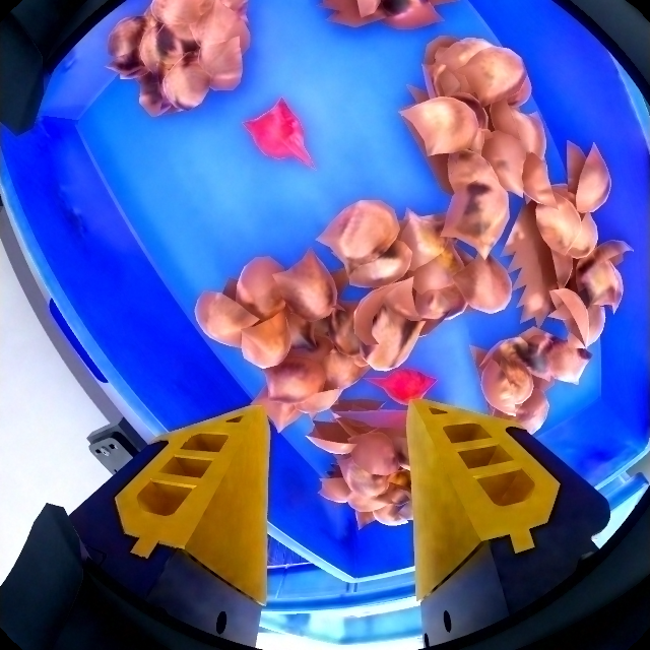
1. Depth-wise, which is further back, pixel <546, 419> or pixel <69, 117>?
pixel <546, 419>
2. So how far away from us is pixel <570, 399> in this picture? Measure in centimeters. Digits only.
19.0
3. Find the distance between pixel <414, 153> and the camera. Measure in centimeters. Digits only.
13.5
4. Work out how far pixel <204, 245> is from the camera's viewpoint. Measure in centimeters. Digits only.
16.2
